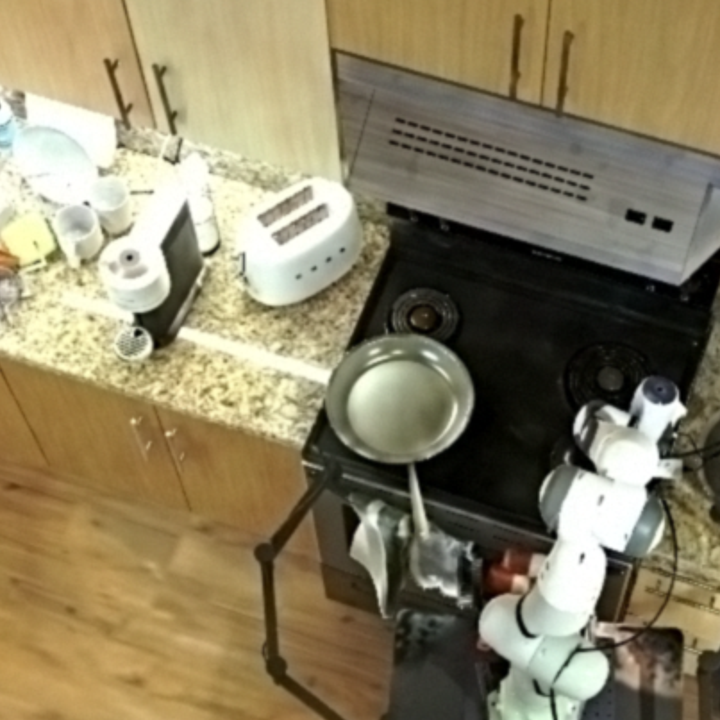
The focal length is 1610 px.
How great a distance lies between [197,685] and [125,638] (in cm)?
23.5

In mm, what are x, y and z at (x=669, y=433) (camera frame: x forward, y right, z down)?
(3063, 594, 140)

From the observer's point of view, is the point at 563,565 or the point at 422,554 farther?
the point at 422,554

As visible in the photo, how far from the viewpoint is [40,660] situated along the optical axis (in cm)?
426.5

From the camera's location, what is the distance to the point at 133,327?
3.631m

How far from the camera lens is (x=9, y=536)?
4441 millimetres

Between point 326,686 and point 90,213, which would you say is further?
point 326,686

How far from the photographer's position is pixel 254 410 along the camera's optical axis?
3609 mm

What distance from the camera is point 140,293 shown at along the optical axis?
11.302 feet

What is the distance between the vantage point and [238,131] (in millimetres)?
3150

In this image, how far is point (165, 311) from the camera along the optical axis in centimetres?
363.8

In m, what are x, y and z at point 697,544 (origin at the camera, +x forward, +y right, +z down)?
(3.403, 0.724, 0.394)

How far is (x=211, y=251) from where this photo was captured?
12.465 ft

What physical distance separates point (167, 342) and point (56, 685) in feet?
3.603

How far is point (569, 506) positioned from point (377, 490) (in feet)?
2.860

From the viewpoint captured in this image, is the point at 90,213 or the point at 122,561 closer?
the point at 90,213

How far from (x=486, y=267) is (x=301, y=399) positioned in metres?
0.517
